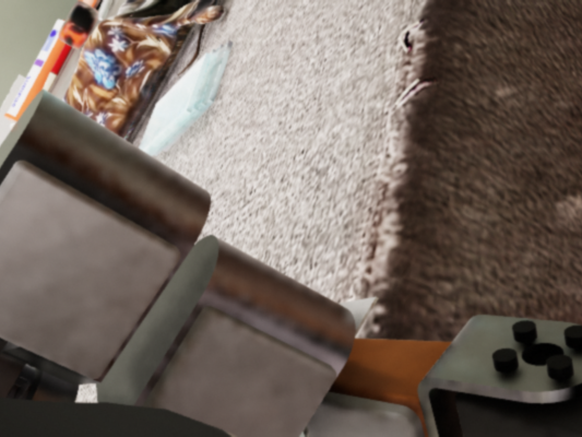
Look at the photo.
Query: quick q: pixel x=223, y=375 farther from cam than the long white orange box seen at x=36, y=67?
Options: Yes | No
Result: No
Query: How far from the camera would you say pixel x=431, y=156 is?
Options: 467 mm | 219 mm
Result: 219 mm
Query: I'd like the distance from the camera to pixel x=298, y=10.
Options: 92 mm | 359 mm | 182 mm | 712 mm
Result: 359 mm
